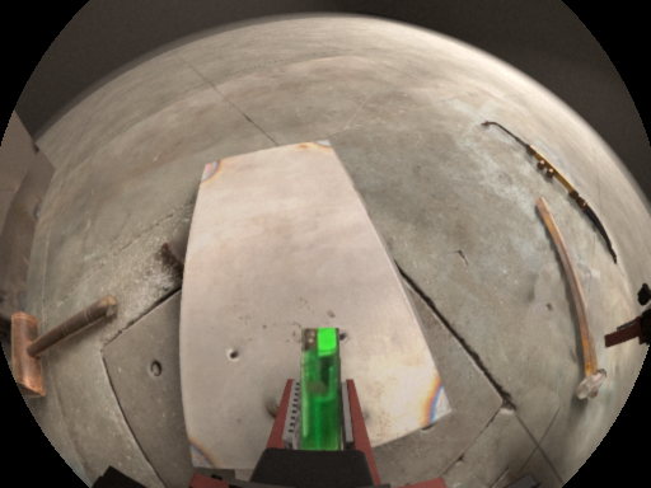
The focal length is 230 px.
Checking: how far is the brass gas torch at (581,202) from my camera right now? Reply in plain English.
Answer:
Somewhere near 34.3 cm.
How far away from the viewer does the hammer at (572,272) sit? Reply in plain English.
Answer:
The hammer at (572,272) sits about 24.4 cm away.
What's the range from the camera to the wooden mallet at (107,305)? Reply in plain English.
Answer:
20.3 cm, roughly.
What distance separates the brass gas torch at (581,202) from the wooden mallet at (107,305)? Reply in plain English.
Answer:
Roughly 99.1 cm in a straight line.
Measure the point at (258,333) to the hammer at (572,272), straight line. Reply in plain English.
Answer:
Approximately 49.3 cm.
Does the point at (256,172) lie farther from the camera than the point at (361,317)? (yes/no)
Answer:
Yes
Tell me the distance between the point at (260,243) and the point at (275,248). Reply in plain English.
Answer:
About 1.7 cm, straight-line.
